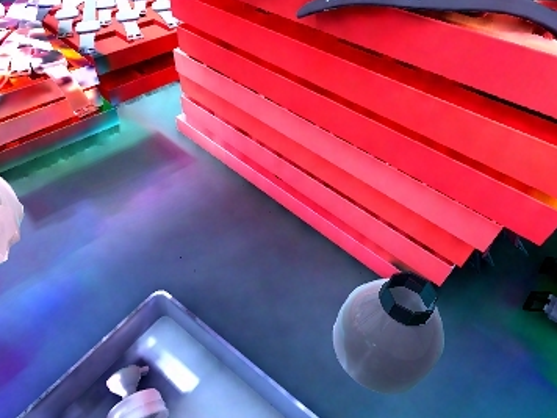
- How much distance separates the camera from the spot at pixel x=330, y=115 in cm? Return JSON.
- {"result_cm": 26.5}
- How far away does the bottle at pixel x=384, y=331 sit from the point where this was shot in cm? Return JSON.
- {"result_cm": 22.5}
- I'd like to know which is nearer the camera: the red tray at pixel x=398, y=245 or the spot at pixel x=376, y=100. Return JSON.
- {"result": "spot at pixel x=376, y=100"}
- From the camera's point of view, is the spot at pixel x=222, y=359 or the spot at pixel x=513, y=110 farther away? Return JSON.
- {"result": "spot at pixel x=222, y=359"}
